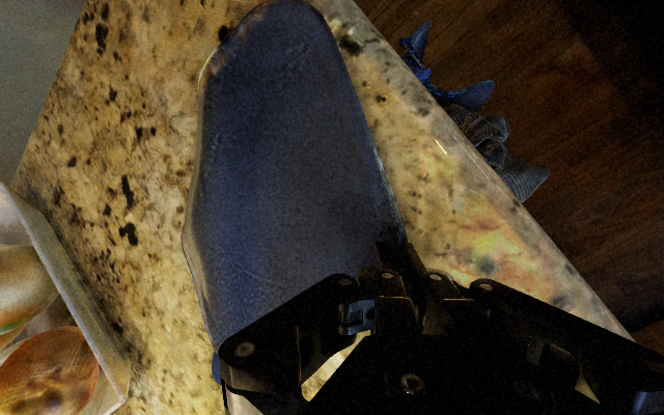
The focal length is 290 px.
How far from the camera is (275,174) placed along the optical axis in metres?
0.197

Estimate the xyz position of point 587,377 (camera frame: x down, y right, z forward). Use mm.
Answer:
(49, 73, 84)

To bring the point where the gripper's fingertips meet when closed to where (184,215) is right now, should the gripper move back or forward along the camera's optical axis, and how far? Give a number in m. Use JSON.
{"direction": "forward", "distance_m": 0.077}

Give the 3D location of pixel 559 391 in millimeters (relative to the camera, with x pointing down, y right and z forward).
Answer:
(47, 58, 74)

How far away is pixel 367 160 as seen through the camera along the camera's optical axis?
16.7 centimetres

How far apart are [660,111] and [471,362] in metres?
1.110

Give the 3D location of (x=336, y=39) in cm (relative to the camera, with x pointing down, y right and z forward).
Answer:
(-9.7, 0.3, 17.0)

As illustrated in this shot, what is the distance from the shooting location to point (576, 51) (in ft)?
2.677

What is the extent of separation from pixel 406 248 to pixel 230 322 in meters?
0.159

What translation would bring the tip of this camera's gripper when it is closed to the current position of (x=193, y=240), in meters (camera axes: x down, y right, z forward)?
(-0.003, -0.146, 0.066)

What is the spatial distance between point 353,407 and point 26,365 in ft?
1.199

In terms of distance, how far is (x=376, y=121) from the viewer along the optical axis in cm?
16.8

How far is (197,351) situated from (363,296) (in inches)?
8.76

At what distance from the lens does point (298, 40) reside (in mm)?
175

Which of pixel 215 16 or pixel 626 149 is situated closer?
pixel 215 16

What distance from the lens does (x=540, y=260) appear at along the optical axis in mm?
147

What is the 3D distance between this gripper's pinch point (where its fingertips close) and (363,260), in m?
0.019

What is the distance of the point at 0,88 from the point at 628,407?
1062 millimetres

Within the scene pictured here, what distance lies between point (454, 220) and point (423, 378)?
0.106 m

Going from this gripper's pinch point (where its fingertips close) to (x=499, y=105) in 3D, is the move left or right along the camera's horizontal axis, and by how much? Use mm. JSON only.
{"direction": "right", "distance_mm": 485}

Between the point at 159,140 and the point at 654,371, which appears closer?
the point at 654,371

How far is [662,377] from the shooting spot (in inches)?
2.99

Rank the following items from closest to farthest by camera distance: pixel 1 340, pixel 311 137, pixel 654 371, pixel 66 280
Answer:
pixel 654 371 < pixel 311 137 < pixel 66 280 < pixel 1 340

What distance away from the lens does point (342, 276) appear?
12.2cm

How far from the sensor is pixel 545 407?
0.205 ft

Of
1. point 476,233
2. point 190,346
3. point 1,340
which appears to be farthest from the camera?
point 1,340

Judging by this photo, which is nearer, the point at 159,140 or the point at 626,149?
the point at 159,140
